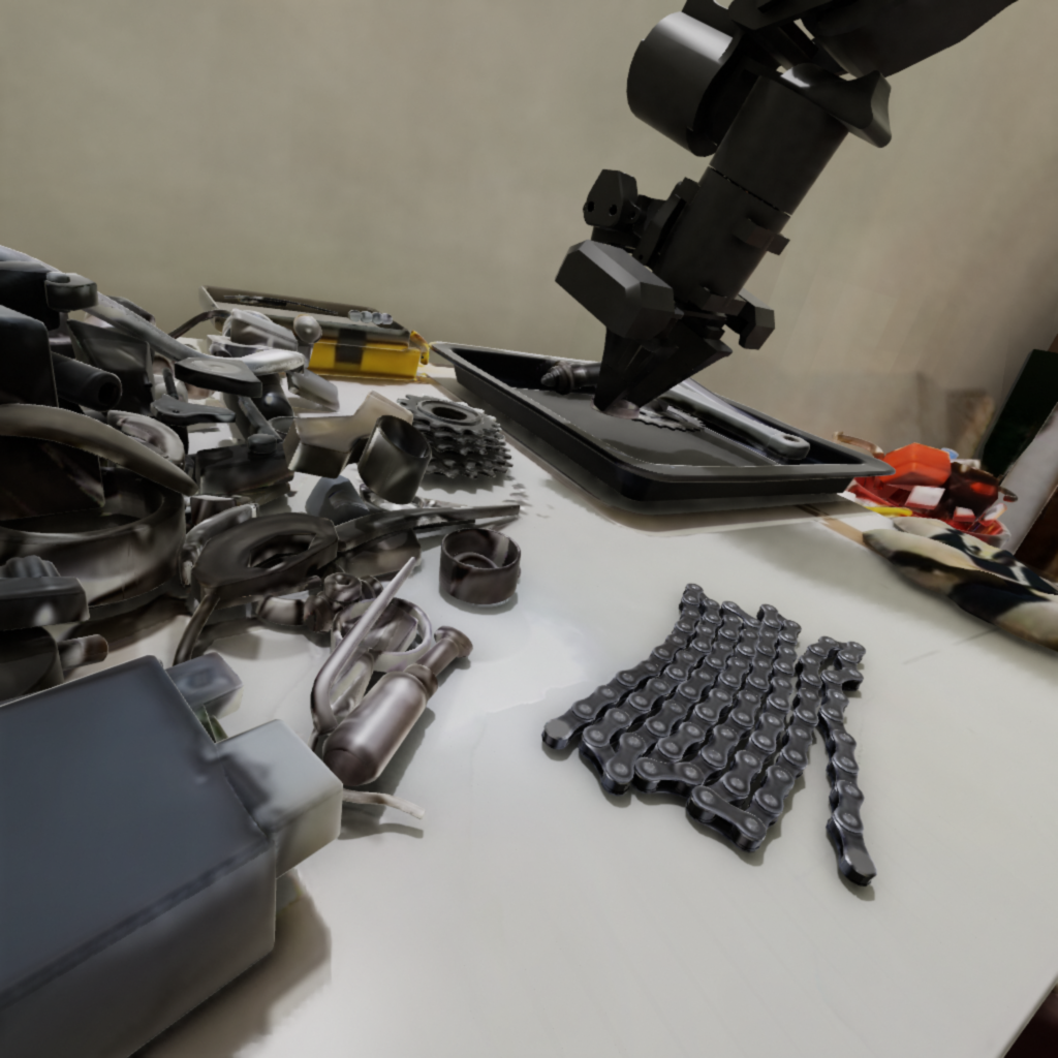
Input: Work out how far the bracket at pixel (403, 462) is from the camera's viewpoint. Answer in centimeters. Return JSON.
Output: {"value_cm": 23.1}
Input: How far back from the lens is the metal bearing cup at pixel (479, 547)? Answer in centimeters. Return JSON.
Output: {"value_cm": 25.8}
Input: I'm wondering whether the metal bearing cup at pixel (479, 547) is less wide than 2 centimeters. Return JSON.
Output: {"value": false}
